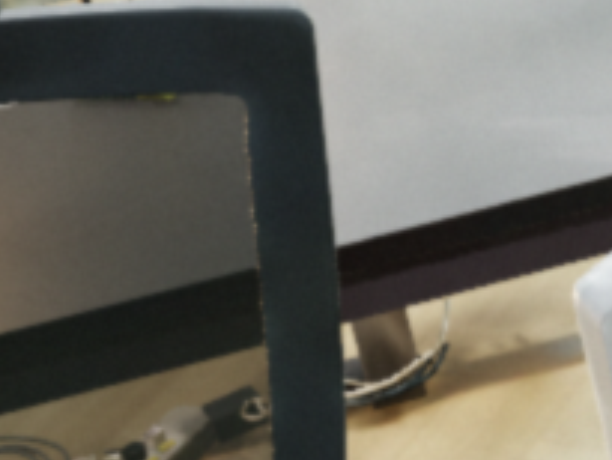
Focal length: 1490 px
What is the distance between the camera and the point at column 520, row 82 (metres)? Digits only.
1.19
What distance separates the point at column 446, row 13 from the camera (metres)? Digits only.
1.37
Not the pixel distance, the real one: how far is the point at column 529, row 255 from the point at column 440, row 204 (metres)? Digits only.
0.08
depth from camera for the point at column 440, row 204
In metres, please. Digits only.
1.03
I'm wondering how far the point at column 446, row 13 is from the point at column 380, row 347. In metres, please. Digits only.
0.83
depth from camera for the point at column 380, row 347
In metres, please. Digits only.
2.12
